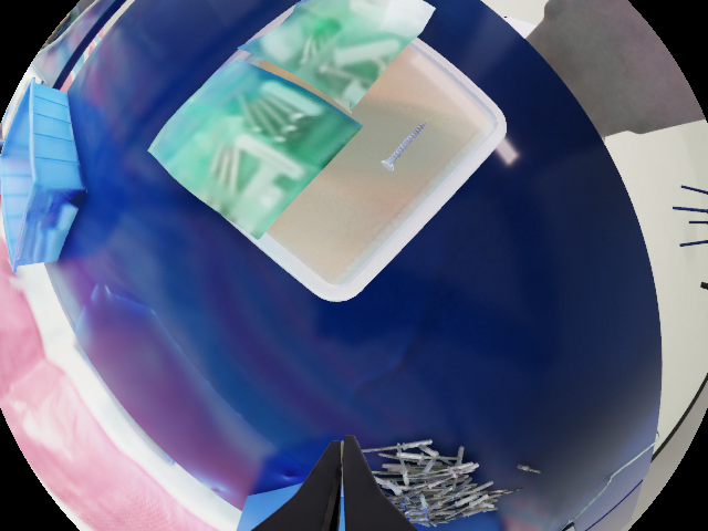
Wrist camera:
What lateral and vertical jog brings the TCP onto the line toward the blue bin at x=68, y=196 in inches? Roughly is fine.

8 to the left / 4 up

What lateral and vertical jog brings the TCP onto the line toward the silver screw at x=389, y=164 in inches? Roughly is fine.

1 to the right / 4 up

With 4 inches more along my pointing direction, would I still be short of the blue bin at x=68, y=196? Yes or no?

No.

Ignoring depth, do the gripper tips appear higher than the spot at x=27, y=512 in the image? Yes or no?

Yes.

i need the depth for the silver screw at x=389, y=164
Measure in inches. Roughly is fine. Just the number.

4

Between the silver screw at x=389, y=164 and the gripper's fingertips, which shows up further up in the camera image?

The silver screw at x=389, y=164.

